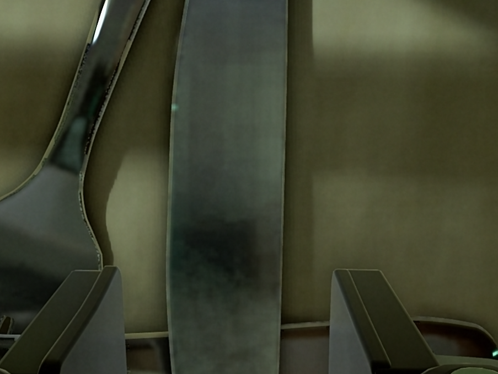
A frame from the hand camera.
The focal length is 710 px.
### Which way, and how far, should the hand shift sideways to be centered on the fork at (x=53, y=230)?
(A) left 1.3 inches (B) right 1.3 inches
A

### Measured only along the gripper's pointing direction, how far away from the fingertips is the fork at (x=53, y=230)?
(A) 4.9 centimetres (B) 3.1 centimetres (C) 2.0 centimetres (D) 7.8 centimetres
B

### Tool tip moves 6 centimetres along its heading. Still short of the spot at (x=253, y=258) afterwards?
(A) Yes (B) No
B

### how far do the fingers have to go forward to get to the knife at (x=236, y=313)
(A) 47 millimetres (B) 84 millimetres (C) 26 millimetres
C

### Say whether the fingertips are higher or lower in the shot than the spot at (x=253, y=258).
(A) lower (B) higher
A

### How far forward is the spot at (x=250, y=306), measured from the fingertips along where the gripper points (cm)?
2.7 centimetres

